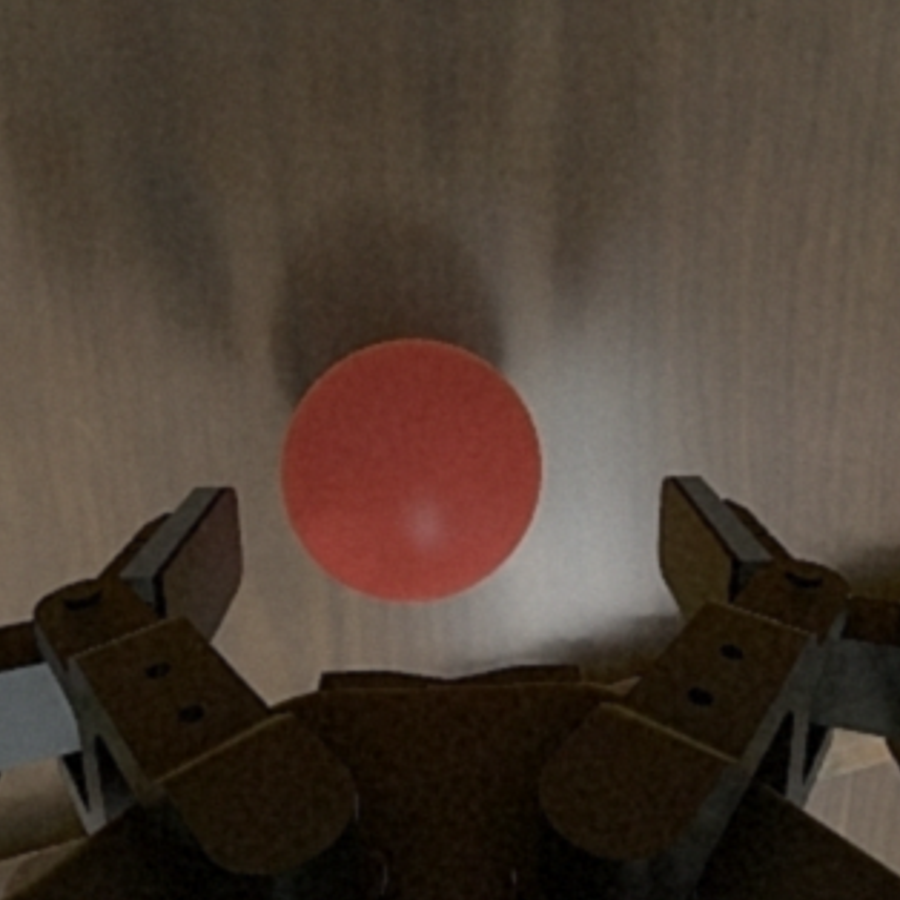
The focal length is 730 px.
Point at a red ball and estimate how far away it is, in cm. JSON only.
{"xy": [391, 425], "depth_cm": 14.8}
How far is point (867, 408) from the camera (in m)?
0.214
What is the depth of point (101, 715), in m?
0.073
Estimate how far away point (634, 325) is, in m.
0.204
